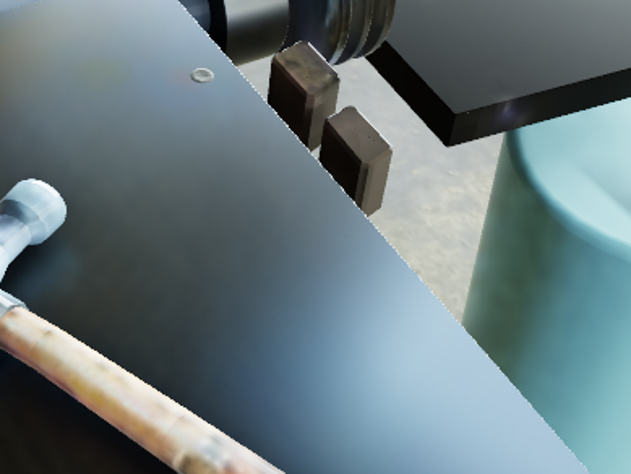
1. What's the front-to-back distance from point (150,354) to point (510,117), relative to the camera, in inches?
Roughly 24.6 inches
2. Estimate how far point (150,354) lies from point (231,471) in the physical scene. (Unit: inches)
Roughly 3.5 inches
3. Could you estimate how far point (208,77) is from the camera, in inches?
Roughly 28.1 inches
